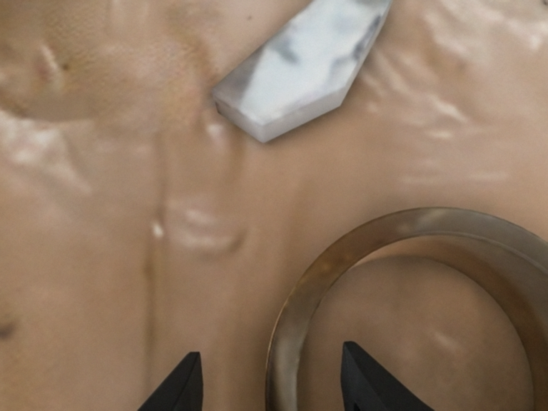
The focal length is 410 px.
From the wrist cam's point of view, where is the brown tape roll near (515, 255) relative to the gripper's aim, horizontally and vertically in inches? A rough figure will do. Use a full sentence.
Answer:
To line the gripper up with the brown tape roll near (515, 255), it should move 3 inches right and 1 inch up.
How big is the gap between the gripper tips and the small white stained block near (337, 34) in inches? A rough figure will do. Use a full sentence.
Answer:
The small white stained block near (337, 34) lies roughly 5 inches from the fingertips.
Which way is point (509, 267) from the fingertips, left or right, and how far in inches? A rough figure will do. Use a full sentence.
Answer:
For the fingers to line up with point (509, 267), the hand should shift 3 inches right.
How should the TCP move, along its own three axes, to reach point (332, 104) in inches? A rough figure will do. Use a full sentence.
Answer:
To touch point (332, 104), the robot must shift its gripper 1 inch right, 2 inches up and 3 inches forward.
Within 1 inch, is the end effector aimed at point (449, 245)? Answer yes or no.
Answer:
No
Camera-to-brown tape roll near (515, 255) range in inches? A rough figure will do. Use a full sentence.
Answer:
The scene depth at the brown tape roll near (515, 255) is 4 inches.
